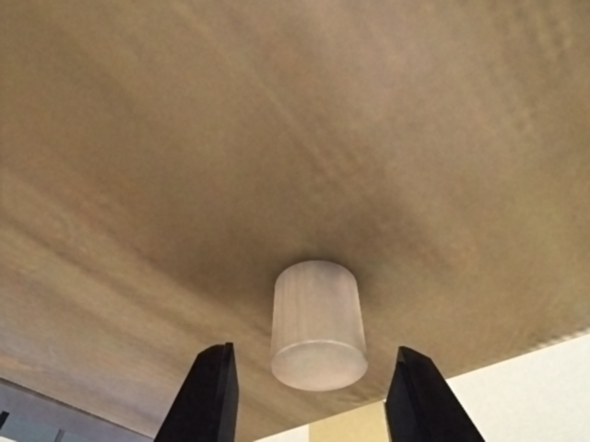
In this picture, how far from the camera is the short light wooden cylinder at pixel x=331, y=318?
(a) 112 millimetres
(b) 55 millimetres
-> (a) 112 millimetres
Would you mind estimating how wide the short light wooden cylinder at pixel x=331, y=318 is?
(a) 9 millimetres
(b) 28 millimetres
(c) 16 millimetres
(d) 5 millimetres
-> (b) 28 millimetres
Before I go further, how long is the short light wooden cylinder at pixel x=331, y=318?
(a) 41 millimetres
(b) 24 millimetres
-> (a) 41 millimetres
